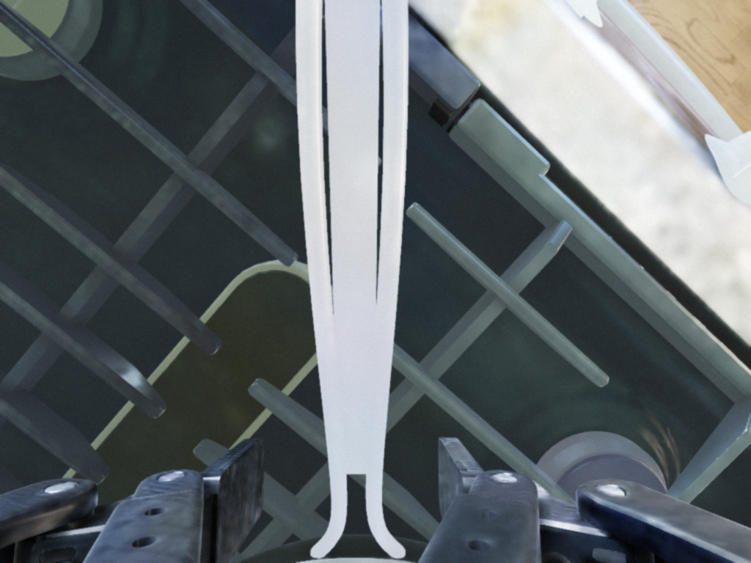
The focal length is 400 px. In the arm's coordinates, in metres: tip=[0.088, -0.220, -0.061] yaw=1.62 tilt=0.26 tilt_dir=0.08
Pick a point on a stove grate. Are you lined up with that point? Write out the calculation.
Stove grate: at (570, 222)
Spot straight below the gripper: (353, 457)
Gap right in the picture ~ 0.104 m
Gap up in the picture ~ 0.080 m
Picture right, in the arm's axes = (cos(yaw), sin(yaw)) = (cos(1.62), sin(1.62)) = (-0.049, 0.999)
Picture up, in the arm's axes = (-sin(yaw), cos(yaw)) = (-0.999, -0.049)
Move = gap right * picture right + gap up * picture up = 0.104 * (-0.049, 0.999) + 0.080 * (-0.999, -0.049) = (-0.085, 0.100) m
Target = tip + move = (0.088, -0.220) + (-0.085, 0.100) = (0.003, -0.120) m
Length of the move = sqrt((-0.085)**2 + 0.100**2) = 0.131 m
Lined up (within 0.02 m)? 0.131 >= 0.02, so no
